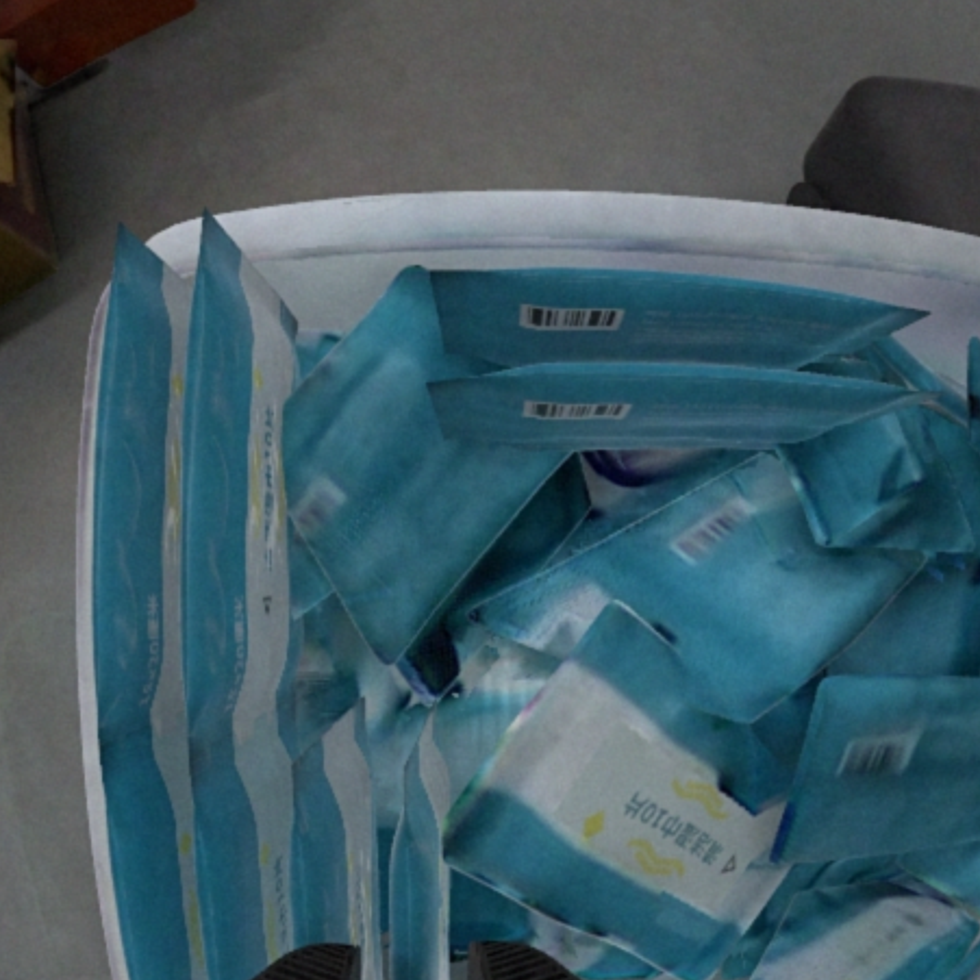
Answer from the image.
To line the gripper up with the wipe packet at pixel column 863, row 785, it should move 0.138 m to the right and 0.026 m up.
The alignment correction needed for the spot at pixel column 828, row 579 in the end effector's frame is 0.128 m to the right and 0.089 m up.
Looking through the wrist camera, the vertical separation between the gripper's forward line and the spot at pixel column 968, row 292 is 0.188 m up.
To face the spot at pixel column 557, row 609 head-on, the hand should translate 0.044 m to the right and 0.081 m up.
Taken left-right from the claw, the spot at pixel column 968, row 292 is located 0.195 m to the right.
